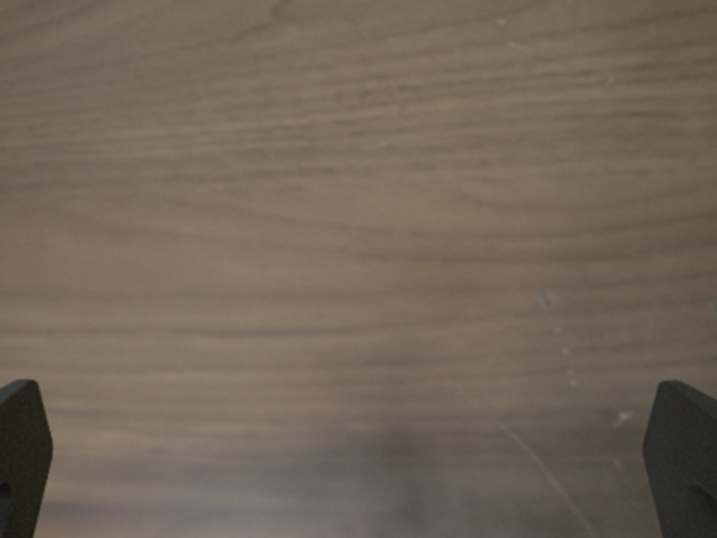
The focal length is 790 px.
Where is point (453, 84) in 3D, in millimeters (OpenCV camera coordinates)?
(30, -57, 247)

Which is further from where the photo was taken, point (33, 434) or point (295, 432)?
point (295, 432)

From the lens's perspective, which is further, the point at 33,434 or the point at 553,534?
the point at 553,534

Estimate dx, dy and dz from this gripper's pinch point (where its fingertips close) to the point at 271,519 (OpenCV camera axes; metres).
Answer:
(-0.023, 0.049, 0.106)

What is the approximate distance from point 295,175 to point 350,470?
0.300 feet

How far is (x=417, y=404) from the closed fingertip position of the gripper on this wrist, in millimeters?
110

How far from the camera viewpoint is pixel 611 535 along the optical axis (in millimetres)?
207

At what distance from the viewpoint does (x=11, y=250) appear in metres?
0.259

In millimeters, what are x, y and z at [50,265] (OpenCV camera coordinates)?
(-100, -1, 256)

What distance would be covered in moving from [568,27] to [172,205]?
5.35 inches

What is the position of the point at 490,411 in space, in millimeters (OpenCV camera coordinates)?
(37, 40, 220)

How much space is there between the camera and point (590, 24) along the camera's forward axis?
0.799 feet

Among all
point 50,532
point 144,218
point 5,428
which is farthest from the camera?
point 144,218

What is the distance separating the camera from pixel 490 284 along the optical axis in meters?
0.229

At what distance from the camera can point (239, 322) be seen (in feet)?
0.786

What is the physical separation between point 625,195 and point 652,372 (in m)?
0.051

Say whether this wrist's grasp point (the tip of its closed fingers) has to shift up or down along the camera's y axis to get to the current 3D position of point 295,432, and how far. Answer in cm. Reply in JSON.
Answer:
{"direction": "down", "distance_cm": 2.6}

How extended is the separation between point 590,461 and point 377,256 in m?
0.083

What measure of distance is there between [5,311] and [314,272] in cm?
10.2

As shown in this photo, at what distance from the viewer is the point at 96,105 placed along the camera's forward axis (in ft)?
0.878

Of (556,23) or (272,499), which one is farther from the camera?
(556,23)

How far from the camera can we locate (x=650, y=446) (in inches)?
4.63

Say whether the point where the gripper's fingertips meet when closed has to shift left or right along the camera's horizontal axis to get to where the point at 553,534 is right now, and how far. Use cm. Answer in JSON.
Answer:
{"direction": "right", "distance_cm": 5.3}

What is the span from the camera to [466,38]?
25.0 centimetres

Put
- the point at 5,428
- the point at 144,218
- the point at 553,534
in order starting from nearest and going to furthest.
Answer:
the point at 5,428 → the point at 553,534 → the point at 144,218

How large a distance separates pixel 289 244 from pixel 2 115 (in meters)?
0.115

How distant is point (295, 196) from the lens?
247 mm
